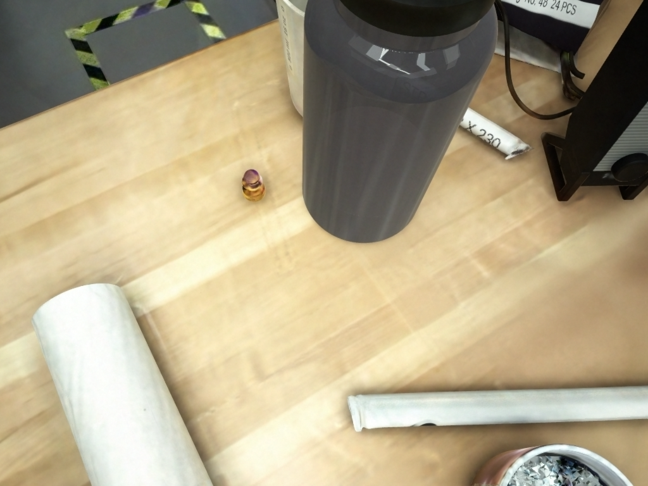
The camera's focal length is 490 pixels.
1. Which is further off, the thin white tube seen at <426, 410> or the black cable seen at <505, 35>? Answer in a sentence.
The black cable is further.
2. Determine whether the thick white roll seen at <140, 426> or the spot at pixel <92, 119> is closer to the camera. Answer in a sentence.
The thick white roll seen at <140, 426> is closest.
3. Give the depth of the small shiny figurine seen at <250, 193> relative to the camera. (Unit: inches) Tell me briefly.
14 inches.
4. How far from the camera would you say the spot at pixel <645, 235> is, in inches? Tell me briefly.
15 inches.
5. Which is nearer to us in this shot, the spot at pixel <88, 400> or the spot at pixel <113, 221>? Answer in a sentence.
The spot at pixel <88, 400> is closest.
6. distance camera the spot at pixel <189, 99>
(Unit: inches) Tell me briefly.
Looks like 16 inches.
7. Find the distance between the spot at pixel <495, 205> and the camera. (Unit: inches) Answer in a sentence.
It's roughly 15 inches from the lens.
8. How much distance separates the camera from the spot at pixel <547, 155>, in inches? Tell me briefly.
Estimated at 16 inches.
